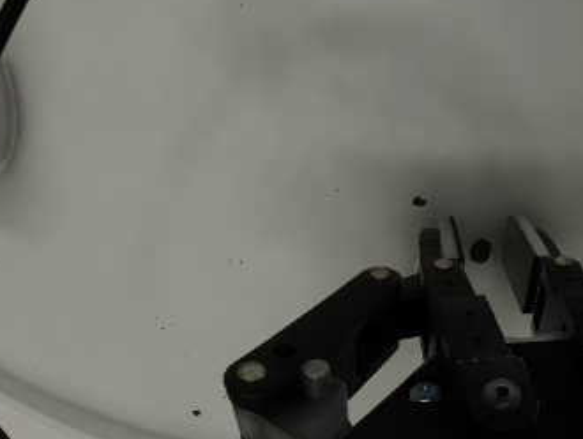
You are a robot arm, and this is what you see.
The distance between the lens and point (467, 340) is 3.1in.
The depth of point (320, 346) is 3.6in.
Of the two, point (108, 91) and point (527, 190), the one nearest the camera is point (527, 190).
